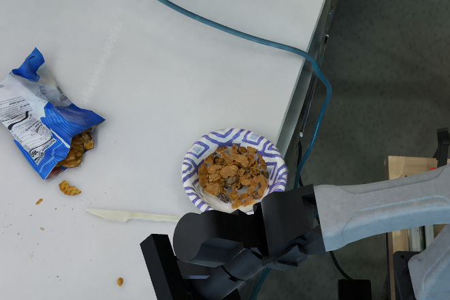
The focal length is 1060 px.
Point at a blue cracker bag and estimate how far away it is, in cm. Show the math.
Pixel: (34, 89)
Endpoints: (5, 77), (72, 148)
Span in pixels = sqrt((72 - 5)^2 + (148 - 77)^2) = 98 px
Physical span: about 14.1 cm
Distance = focal length * physical span / span in pixels = 1060 * 14.1 / 98 = 152.5 cm
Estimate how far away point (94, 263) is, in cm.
149.1
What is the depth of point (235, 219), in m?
1.211
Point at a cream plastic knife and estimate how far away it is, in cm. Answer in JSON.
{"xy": [118, 215], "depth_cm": 152.3}
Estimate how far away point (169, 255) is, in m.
1.245
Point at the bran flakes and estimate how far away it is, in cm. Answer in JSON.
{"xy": [246, 158], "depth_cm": 155.7}
